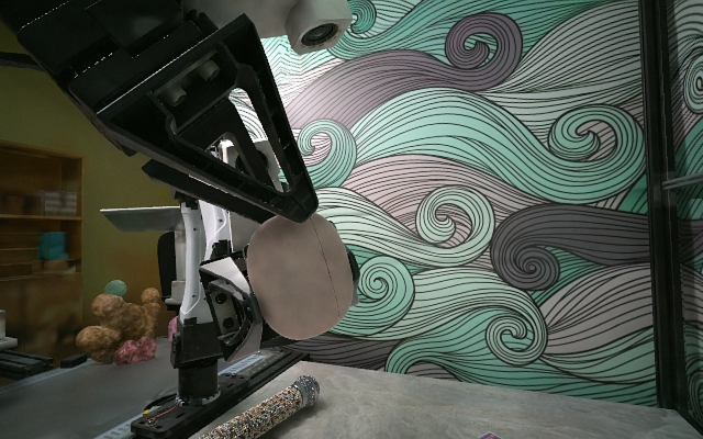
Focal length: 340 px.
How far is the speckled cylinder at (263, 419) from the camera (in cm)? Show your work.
Actual size: about 3.8 cm
Opposite edges: (255, 406), (269, 429)
Apparent size = sqrt((269 - 255)^2 + (429 - 406)^2) = 27 px
Distance from the camera = focal length * actual size / apparent size = 340 * 3.8 / 27 = 47.9 cm
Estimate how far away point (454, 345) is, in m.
0.735
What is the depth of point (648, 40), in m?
0.600
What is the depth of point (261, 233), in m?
0.162
